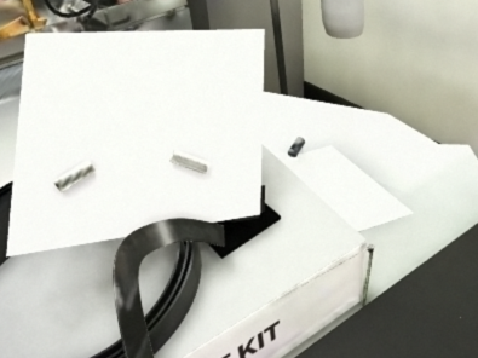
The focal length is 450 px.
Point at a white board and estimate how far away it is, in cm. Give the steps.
Position in the image: (111, 140)
Edges: (17, 144), (261, 140)
Size in the image = √((261 − 17)² + (144 − 140)²) = 244 px
Actual size ≈ 22.9 cm
Depth = focal length × actual size ÷ size in the image = 450 × 22.9 ÷ 244 = 42.2 cm
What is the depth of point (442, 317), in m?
0.50
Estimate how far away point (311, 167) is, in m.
0.75
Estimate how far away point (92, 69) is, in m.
0.43
